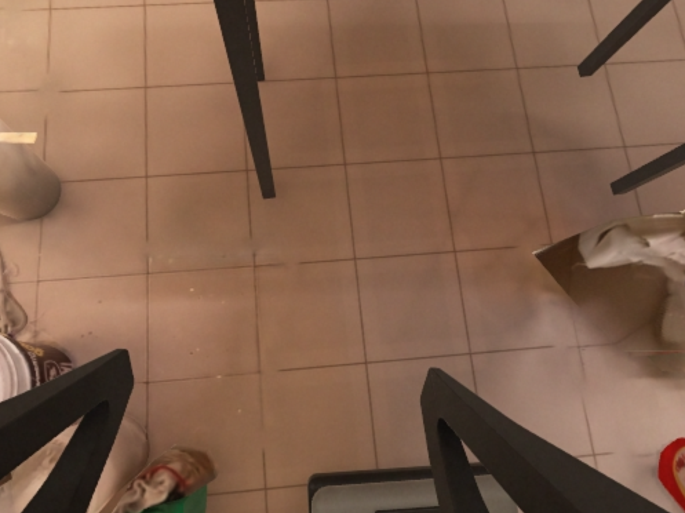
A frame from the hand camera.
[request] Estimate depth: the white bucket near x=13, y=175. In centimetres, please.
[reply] Approx. 89 cm
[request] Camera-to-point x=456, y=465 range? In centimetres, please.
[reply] Approx. 10 cm
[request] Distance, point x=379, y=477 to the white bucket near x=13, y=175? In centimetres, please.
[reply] Approx. 117 cm
